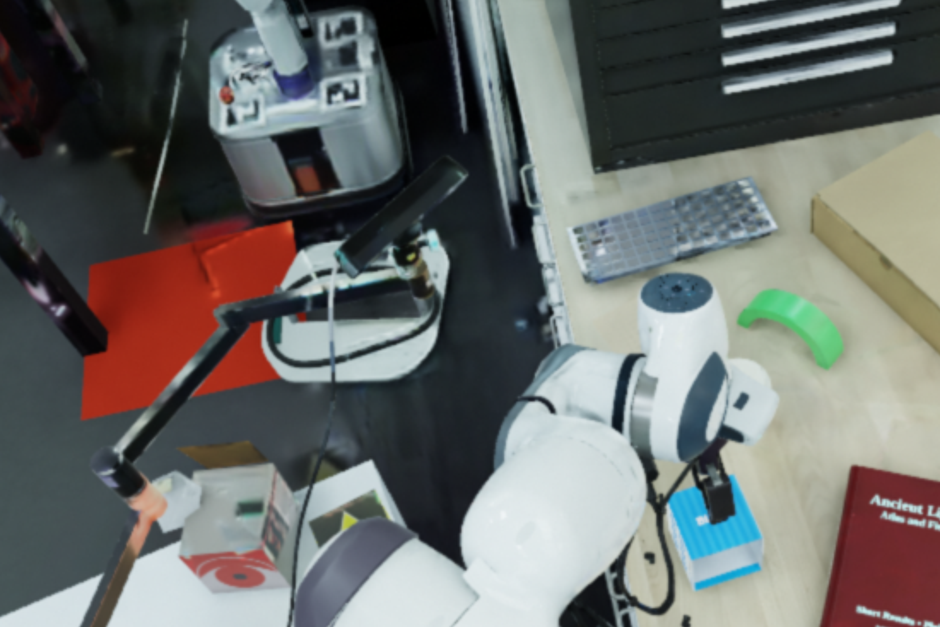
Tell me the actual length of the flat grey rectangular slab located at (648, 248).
roughly 0.30m
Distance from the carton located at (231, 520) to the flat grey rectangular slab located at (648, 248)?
roughly 0.76m
